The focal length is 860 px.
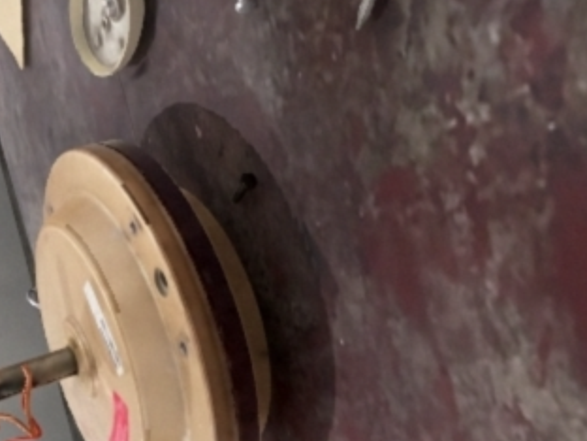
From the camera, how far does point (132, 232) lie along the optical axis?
1.194ft

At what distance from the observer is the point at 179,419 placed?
1.188ft

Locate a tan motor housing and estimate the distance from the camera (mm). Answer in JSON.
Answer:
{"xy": [110, 317], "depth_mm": 365}

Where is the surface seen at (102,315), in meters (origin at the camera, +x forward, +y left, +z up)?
(0.372, 0.083, -0.042)

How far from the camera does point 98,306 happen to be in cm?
37.4

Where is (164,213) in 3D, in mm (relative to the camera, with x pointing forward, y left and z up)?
(355, 53, 2)

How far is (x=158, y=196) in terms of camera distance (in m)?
0.362

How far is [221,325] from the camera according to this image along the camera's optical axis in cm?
34.4

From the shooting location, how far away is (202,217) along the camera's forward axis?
392 millimetres

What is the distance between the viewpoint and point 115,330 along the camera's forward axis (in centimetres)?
36.3

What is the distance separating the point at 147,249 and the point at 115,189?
3.3 cm

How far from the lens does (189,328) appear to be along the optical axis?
0.339 m
